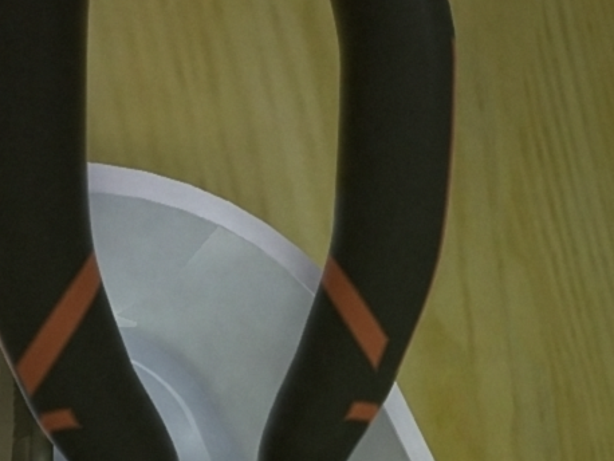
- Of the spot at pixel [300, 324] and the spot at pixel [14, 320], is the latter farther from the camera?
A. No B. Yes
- A.
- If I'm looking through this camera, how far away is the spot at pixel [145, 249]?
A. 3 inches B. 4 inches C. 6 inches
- B.
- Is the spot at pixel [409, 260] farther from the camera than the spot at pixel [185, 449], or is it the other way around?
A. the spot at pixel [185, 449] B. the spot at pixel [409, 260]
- A.
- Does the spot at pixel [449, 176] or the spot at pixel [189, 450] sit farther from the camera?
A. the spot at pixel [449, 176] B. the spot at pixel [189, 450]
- B.
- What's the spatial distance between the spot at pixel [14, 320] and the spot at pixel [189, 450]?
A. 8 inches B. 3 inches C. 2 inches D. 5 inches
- B.
